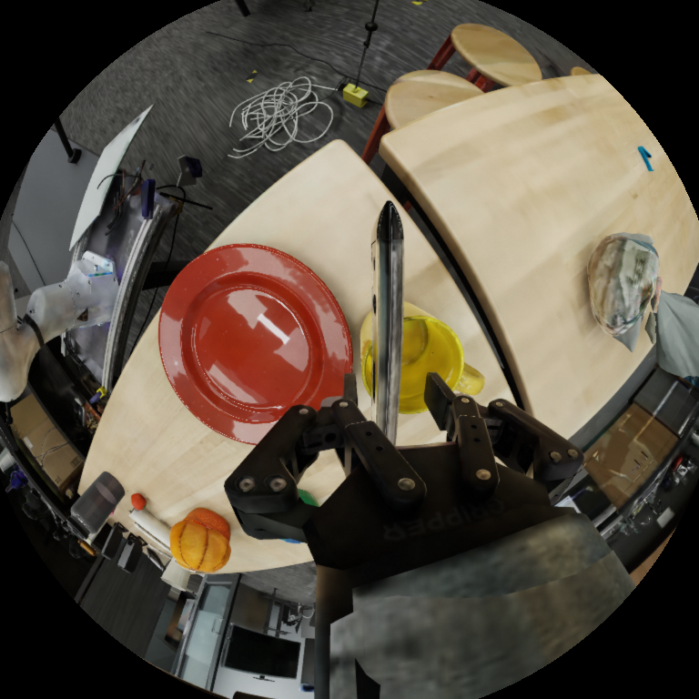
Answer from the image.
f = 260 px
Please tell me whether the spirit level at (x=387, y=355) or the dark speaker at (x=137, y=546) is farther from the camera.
The dark speaker
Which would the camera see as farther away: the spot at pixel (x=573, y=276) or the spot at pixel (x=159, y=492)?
The spot at pixel (x=159, y=492)
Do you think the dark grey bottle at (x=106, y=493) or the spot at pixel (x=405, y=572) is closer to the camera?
The spot at pixel (x=405, y=572)
